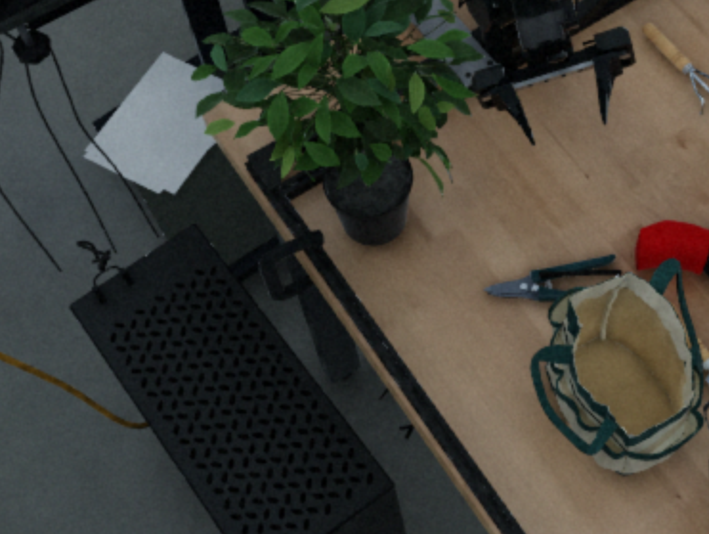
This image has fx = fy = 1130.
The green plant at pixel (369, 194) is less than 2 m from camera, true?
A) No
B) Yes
B
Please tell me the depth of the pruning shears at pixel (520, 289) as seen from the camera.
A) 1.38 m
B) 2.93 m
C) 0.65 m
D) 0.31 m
A
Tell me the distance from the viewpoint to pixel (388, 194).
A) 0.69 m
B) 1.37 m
B
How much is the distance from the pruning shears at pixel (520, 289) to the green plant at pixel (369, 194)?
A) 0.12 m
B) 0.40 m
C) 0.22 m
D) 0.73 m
C
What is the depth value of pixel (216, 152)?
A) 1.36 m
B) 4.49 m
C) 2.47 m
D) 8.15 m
C
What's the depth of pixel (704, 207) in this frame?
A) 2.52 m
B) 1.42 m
B
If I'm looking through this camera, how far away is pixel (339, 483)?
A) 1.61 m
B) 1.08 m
A
